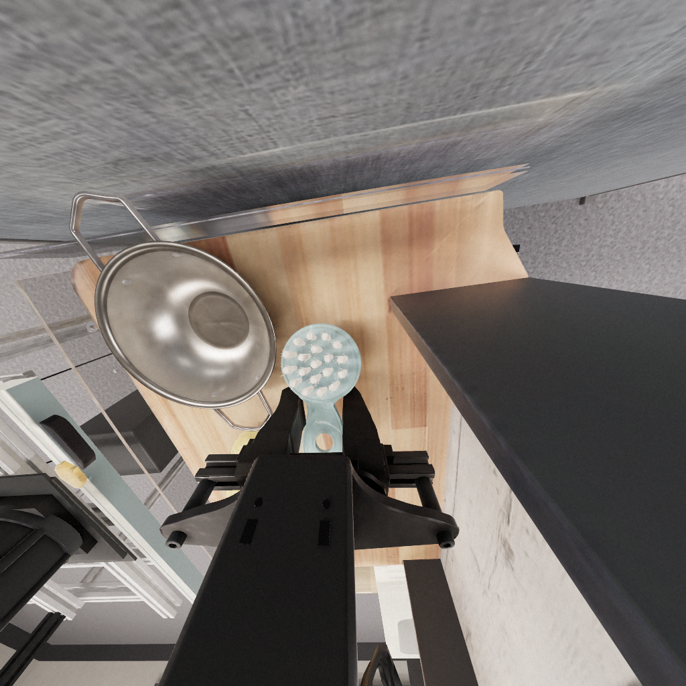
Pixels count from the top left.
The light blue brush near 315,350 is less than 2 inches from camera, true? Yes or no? No
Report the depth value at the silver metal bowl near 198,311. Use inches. 5.6 inches
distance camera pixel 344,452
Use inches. 3.5 inches
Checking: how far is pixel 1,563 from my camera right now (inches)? 7.2 inches
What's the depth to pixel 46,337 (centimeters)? 38.5 centimeters
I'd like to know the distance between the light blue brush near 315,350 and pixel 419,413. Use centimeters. 12.2 centimeters
